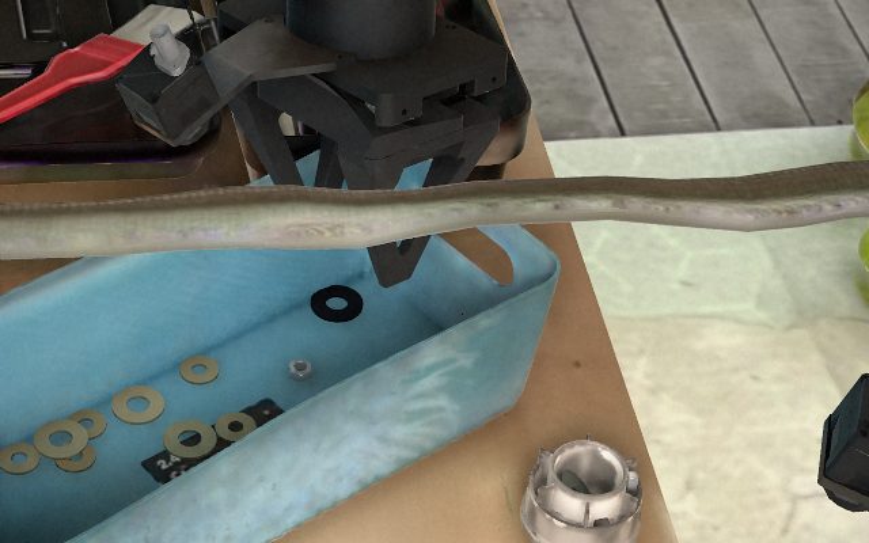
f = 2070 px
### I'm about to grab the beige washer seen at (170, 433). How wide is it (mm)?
23 mm

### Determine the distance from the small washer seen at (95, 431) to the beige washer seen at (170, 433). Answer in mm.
31 mm

